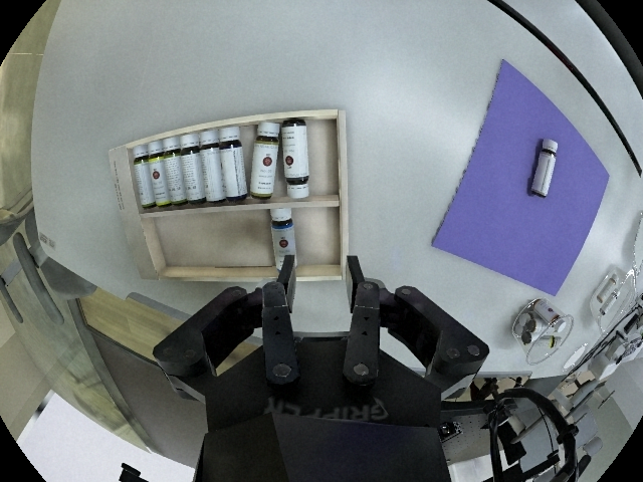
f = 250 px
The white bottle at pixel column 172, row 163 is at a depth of 23 centimeters.
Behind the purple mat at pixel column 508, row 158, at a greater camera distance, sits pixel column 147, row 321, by 110 centimeters.
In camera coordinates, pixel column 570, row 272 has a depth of 31 centimeters.
